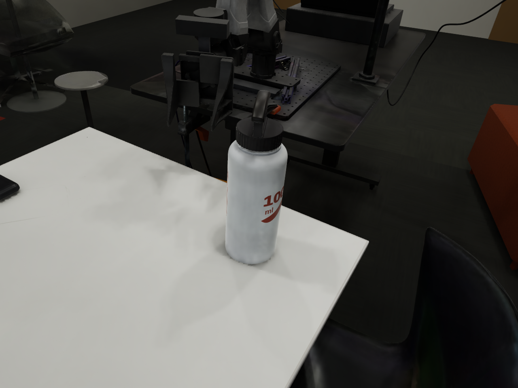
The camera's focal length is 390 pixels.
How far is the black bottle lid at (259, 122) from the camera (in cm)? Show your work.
Actual size ~ 8.6 cm
Edge pixels: (259, 90), (259, 151)
Size in the image = 151 - 90 = 61 px
Distance from the camera = focal length * actual size / size in the image = 390 * 8.6 / 61 = 55.0 cm
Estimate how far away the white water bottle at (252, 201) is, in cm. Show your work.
Actual size ~ 8.7 cm
Edge pixels: (226, 200), (281, 204)
Size in the image = sqrt((281 - 226)**2 + (204 - 200)**2) = 55 px
Distance from the camera = focal length * actual size / size in the image = 390 * 8.7 / 55 = 61.7 cm
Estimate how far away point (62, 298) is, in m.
0.59
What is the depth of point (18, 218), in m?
0.73
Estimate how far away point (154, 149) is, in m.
2.38
